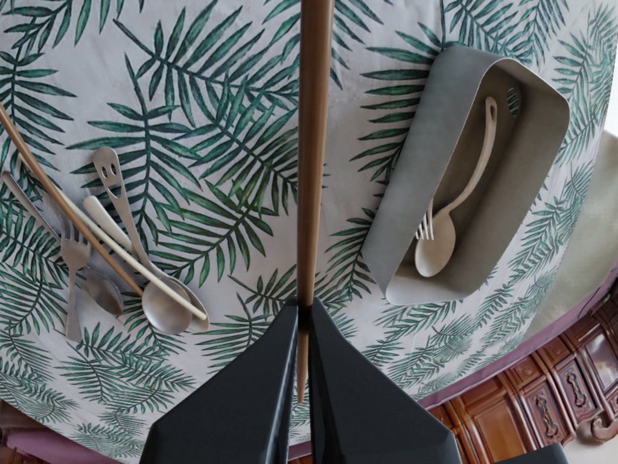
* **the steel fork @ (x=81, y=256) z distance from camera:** 21.5 cm.
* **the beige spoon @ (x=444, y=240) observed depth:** 30.9 cm.
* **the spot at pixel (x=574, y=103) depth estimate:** 25.6 cm.
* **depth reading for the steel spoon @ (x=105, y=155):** 18.1 cm.
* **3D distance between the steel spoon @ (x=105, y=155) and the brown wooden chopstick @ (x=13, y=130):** 6.9 cm.
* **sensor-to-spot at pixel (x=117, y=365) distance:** 31.4 cm.
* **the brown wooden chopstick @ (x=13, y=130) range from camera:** 11.9 cm.
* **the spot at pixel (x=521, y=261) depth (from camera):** 40.6 cm.
